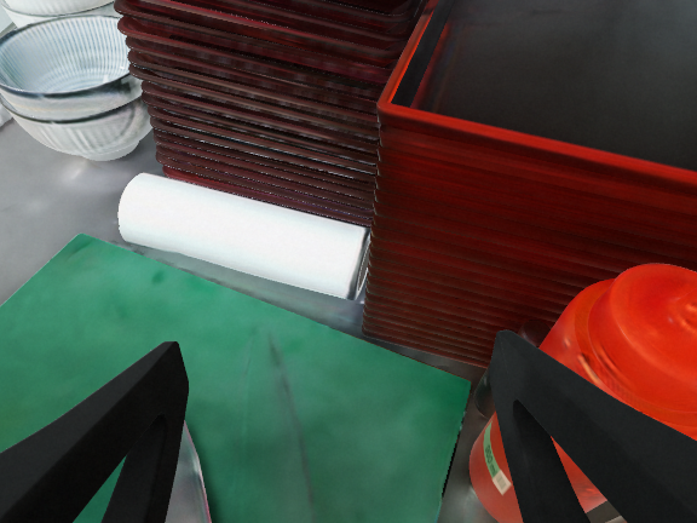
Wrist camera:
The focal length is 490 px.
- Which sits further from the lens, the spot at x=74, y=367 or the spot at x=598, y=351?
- the spot at x=74, y=367
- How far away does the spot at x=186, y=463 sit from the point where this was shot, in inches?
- 13.3 inches
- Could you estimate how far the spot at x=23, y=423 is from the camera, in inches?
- 14.0 inches
